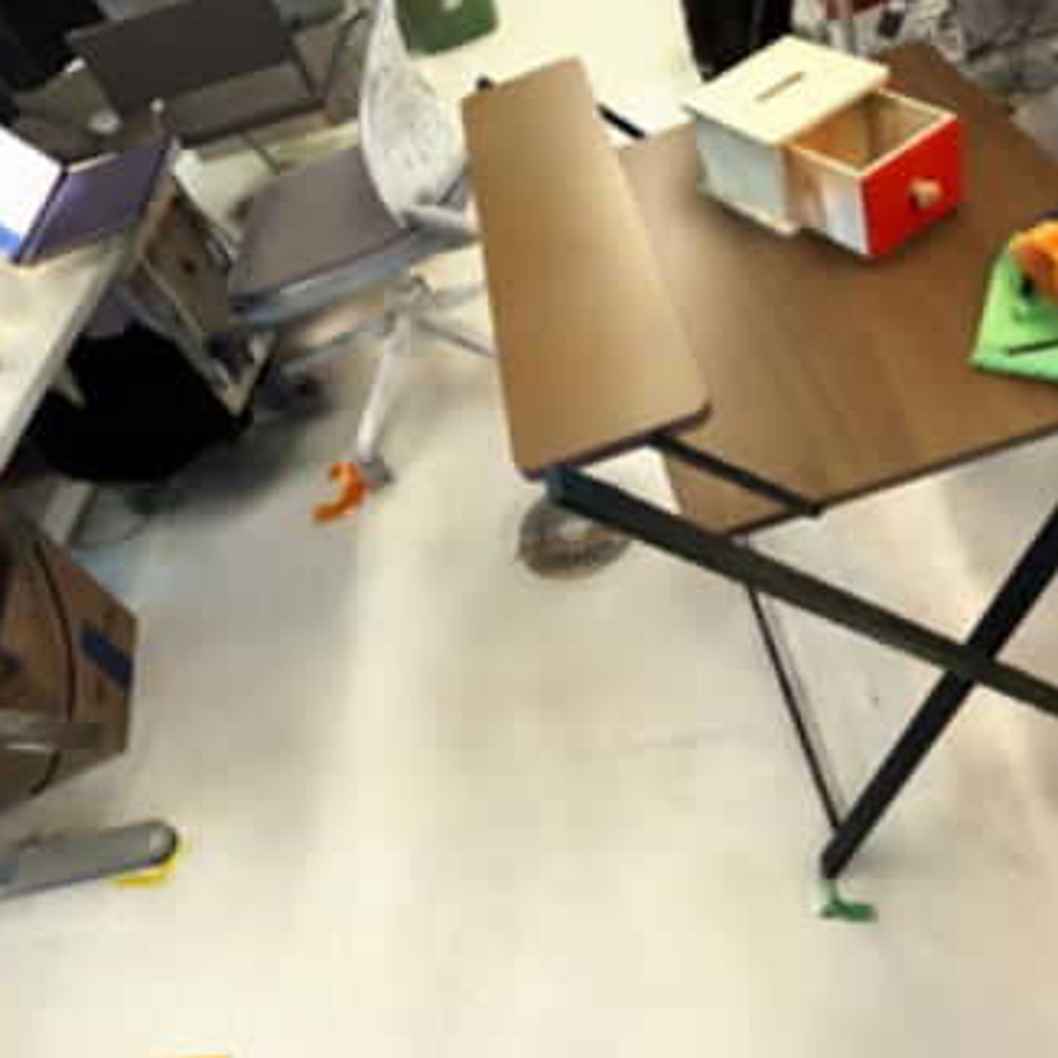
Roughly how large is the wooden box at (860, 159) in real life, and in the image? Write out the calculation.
Real span ≈ 29.2 cm
Opposite edges: (680, 102), (963, 192)
Span in pixels = sqrt((963 - 680)^2 + (192 - 102)^2) = 297 px
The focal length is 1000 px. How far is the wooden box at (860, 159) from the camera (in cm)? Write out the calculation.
Depth = focal length * real span / span in pixels = 1000 * 29.2 / 297 = 98.3 cm
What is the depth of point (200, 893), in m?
1.476
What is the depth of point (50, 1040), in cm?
138.4
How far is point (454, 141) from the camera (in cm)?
180.5
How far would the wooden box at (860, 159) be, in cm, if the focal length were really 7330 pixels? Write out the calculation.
Depth = focal length * real span / span in pixels = 7330 * 29.2 / 297 = 720.7 cm
